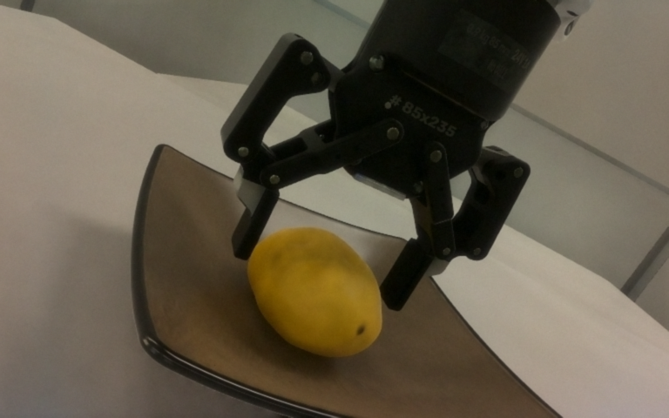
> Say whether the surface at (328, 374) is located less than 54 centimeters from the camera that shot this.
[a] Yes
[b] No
a
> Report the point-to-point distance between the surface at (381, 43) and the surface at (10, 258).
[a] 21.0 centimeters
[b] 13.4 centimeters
a
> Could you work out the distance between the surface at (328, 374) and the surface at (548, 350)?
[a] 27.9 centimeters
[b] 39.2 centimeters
b
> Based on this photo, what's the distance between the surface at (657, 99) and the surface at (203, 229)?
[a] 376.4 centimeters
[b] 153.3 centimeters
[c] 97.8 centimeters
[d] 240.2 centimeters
b
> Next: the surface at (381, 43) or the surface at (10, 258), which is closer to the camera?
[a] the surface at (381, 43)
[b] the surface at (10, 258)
a
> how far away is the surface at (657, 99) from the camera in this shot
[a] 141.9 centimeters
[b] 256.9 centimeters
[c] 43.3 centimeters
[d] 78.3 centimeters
a
